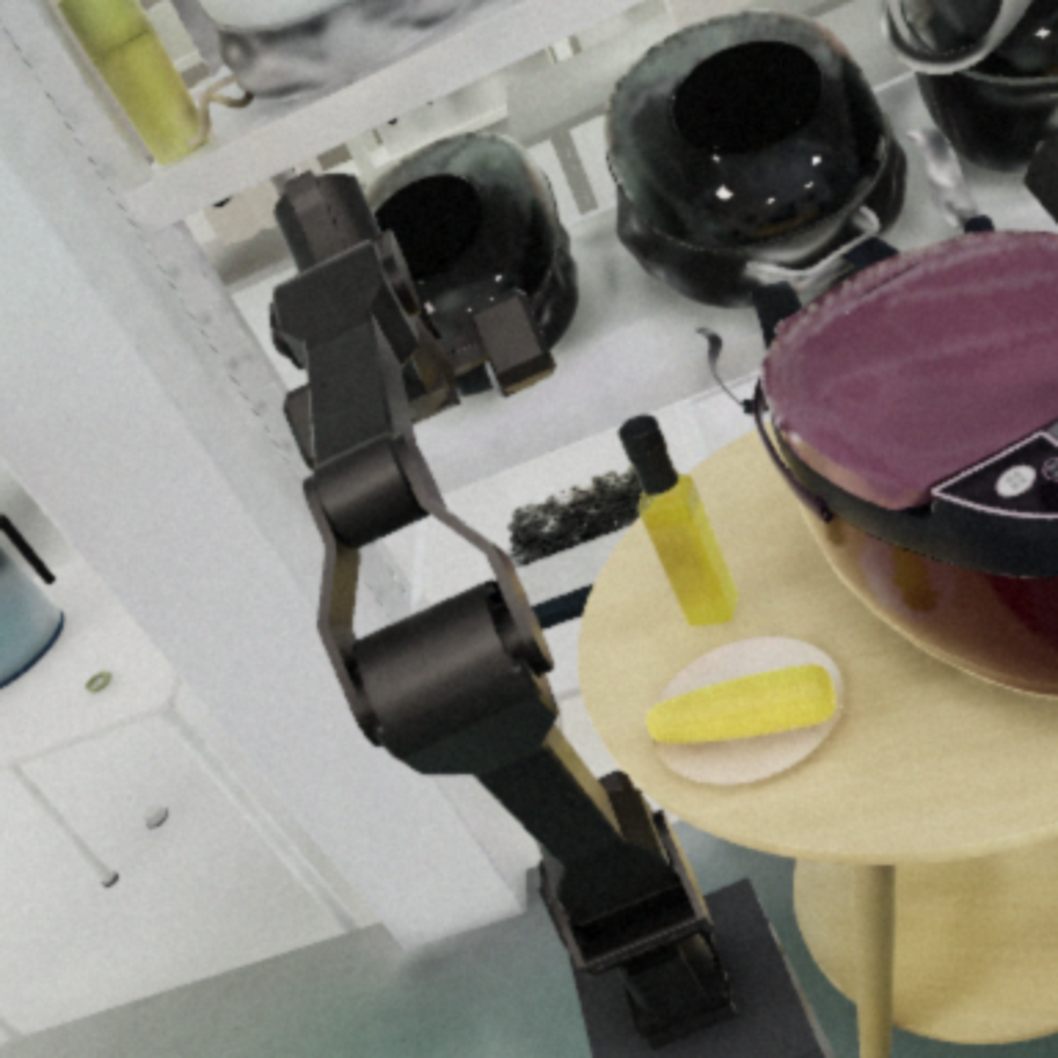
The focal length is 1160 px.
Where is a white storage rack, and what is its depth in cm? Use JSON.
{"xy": [483, 48], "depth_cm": 115.7}
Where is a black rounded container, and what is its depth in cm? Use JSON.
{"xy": [800, 199], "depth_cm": 131.5}
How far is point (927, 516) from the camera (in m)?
0.73
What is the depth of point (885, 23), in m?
1.15
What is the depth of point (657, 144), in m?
1.40
